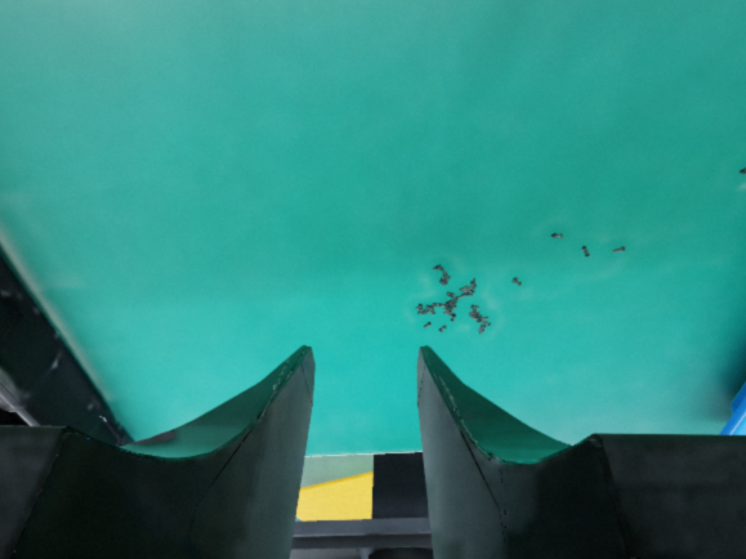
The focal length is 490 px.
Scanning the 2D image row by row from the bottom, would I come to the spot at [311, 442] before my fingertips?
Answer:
yes
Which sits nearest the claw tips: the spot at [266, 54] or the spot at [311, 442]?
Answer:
the spot at [266, 54]
